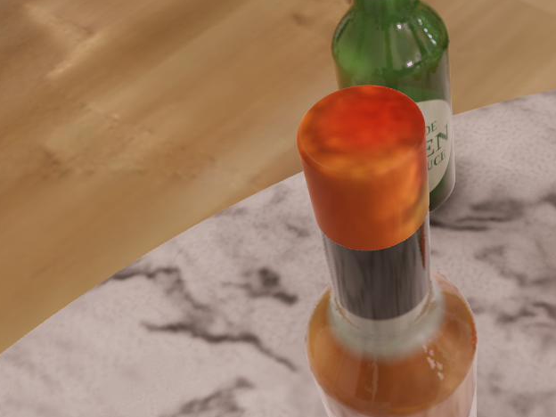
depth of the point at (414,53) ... 10.4 in
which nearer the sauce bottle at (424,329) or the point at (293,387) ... the sauce bottle at (424,329)
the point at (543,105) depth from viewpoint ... 14.4 in
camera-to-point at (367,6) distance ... 10.1 in
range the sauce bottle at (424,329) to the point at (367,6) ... 5.2 in
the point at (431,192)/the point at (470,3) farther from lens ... the point at (470,3)
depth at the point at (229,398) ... 12.0 in
